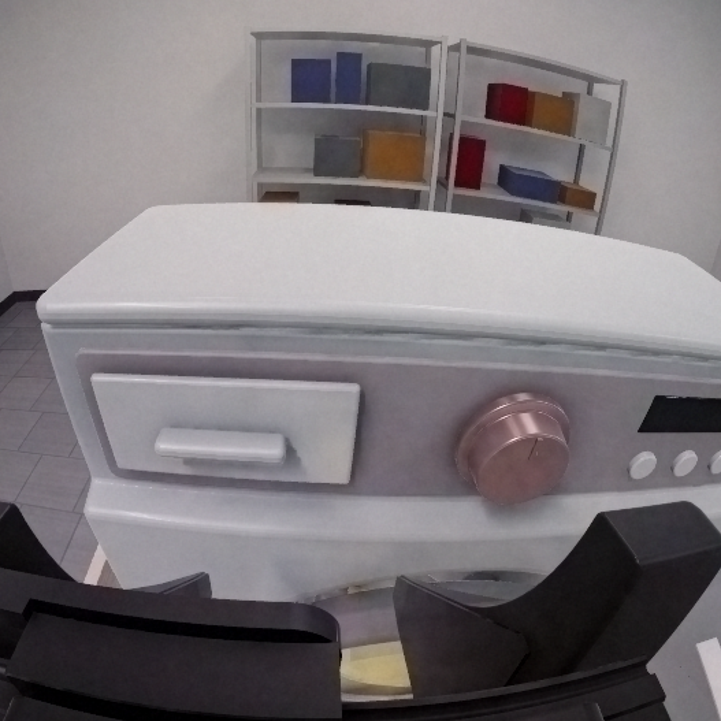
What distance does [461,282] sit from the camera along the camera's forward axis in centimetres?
17.5

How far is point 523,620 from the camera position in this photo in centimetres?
6.6

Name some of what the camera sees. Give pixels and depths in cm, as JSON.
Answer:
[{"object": "washing machine soap drawer", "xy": [283, 417], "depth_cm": 16.6}, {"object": "washing machine dial", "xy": [519, 460], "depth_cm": 16.4}]

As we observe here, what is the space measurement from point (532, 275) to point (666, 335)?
2.50 inches

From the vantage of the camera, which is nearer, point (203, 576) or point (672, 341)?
point (203, 576)

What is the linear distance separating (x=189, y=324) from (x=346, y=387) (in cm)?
5.8

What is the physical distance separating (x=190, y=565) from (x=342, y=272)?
155mm

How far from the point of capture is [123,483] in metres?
0.191

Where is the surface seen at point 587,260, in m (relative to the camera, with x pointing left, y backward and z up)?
(-0.122, -0.226, 0.054)

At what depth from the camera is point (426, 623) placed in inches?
4.39

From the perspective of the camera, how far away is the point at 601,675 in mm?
36

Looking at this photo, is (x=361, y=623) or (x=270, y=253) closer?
(x=270, y=253)

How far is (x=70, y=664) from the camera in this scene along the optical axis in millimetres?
27

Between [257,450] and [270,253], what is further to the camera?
[270,253]

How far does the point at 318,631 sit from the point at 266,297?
0.413ft

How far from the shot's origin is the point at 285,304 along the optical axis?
149 mm

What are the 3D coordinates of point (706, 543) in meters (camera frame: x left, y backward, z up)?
(-0.046, -0.046, -0.022)

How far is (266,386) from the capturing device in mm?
158
